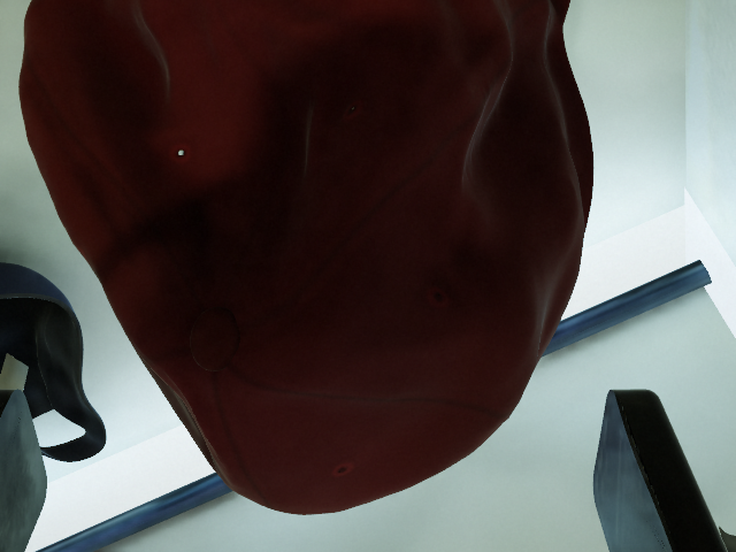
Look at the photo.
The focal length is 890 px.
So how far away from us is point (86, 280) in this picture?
Estimated at 0.477 m.

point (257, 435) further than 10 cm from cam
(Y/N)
Y

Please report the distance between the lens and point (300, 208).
Estimated at 0.213 m.

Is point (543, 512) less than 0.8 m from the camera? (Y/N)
Y

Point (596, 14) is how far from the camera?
Roughly 0.426 m.

